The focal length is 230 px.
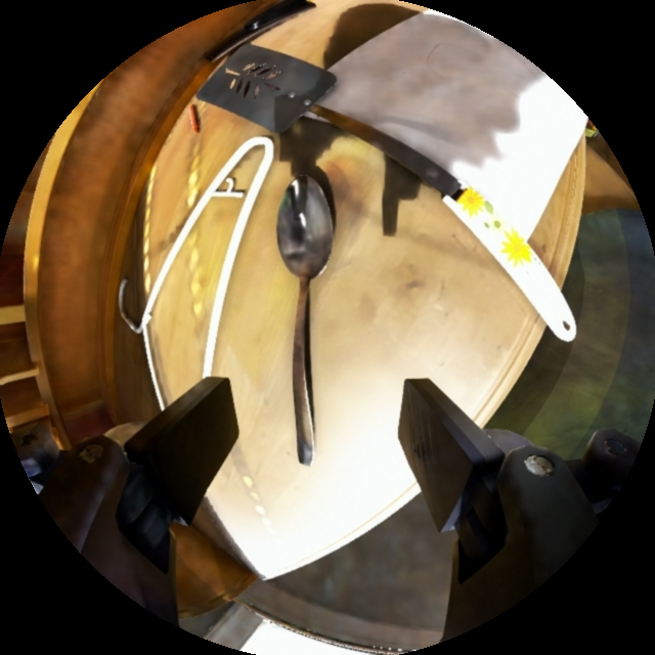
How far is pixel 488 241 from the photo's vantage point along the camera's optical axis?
10.1 cm

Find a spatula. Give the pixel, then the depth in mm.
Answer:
(295,89), 117 mm

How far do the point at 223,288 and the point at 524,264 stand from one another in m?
0.207

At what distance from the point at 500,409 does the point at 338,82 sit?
456 millimetres

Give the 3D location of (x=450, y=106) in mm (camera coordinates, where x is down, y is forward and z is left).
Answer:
(-160, 94, -89)

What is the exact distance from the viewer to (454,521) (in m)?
0.028

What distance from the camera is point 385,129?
0.115m

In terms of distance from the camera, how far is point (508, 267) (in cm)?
10.0

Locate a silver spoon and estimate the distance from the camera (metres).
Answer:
(302, 258), 0.144 metres

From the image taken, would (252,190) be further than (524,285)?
Yes

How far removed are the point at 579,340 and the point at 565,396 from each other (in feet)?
0.251

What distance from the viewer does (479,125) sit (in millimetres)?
91

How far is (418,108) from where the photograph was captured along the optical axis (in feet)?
0.339

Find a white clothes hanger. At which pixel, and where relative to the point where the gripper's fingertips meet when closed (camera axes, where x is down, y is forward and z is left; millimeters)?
(186, 229), offset (-117, 113, 132)

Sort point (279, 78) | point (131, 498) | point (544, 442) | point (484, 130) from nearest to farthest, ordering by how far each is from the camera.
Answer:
point (131, 498) < point (484, 130) < point (279, 78) < point (544, 442)

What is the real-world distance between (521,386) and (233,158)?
0.458m

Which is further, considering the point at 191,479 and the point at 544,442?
the point at 544,442

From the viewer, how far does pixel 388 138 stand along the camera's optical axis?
112 mm

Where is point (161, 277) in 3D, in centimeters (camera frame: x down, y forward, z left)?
(-5.3, 20.0, 17.9)

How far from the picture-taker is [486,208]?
9.7 cm
